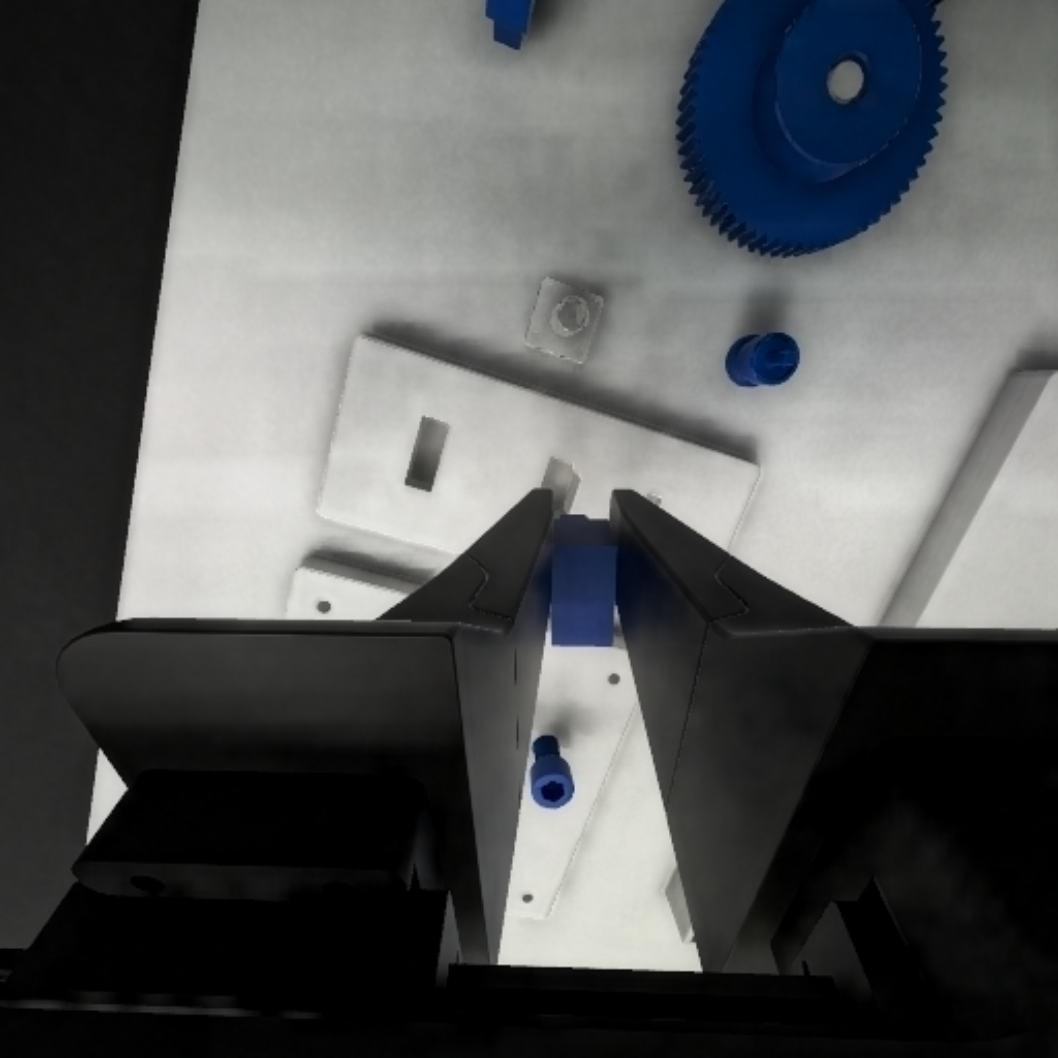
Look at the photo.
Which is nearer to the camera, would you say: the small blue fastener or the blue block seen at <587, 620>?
the blue block

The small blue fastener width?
13 millimetres

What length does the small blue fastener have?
21 millimetres

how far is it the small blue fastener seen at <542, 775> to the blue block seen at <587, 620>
73 millimetres

